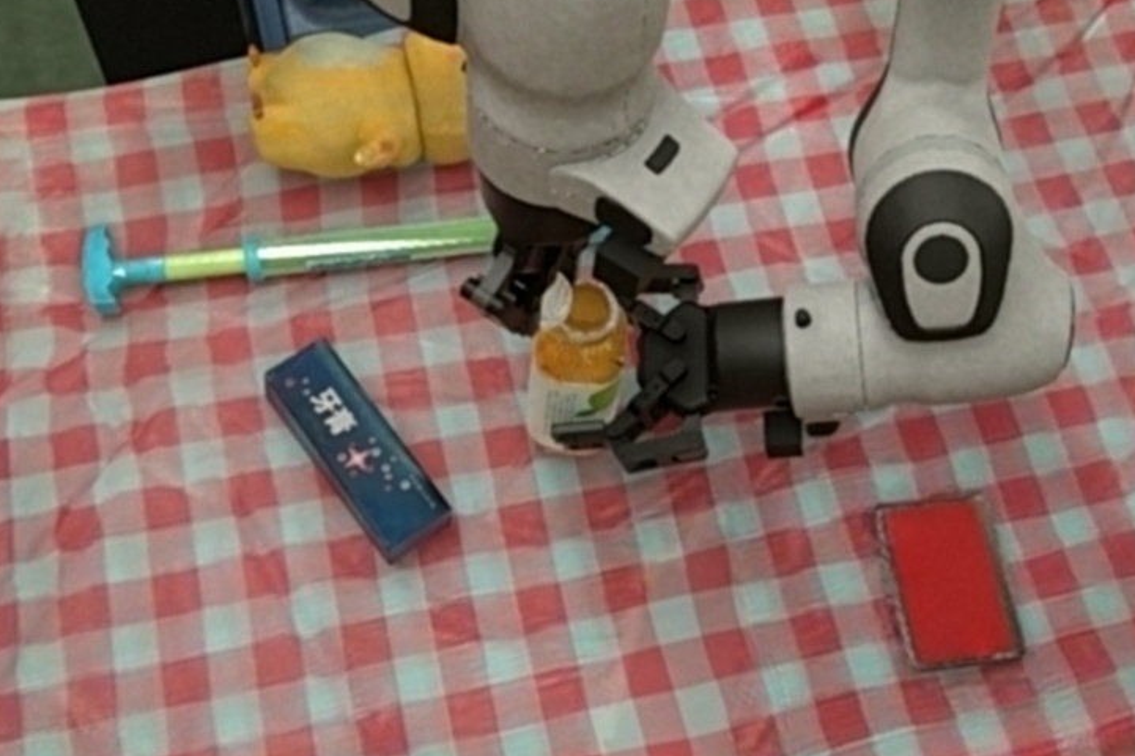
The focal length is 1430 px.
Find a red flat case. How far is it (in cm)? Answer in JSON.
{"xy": [937, 610], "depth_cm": 99.8}
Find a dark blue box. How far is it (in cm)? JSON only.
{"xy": [380, 455], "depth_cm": 98.9}
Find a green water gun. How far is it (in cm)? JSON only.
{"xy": [342, 246], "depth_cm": 106.4}
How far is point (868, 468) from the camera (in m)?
1.051
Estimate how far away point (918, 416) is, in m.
1.072
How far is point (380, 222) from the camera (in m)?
1.107
